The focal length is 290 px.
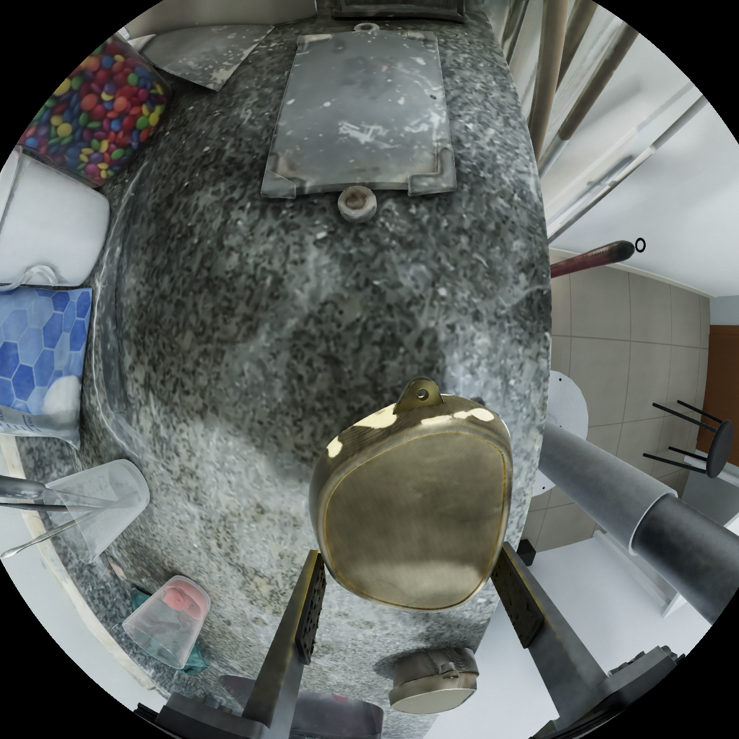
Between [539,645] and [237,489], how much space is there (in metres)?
0.212

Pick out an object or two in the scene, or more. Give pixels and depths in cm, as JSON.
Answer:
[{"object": "translucent cup", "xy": [92, 502], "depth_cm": 13.1}, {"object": "grey metal plate", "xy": [350, 92], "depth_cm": 14.9}, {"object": "wide metal scraper", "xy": [217, 78], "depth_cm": 15.1}, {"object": "brass flask", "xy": [443, 536], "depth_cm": 10.1}]

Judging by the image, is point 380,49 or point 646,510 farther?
point 646,510

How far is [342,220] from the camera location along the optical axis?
171mm

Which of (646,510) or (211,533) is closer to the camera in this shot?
(211,533)

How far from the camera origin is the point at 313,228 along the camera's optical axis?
17.3 centimetres

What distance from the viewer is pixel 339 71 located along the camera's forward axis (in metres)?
0.146

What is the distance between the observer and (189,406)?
190 mm

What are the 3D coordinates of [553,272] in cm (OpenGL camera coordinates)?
(31.6, 16.6, -41.5)

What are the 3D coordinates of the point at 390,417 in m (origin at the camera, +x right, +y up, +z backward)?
(0.008, -0.018, -0.107)

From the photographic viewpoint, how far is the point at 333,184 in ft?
0.518

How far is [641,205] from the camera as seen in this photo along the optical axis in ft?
1.581

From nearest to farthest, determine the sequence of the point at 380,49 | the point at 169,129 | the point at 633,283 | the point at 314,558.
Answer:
the point at 314,558 < the point at 380,49 < the point at 169,129 < the point at 633,283

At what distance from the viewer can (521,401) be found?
0.179 metres

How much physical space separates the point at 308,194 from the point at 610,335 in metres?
1.573

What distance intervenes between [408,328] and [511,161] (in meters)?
0.153

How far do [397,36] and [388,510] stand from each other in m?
0.355

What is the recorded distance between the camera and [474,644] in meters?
0.210
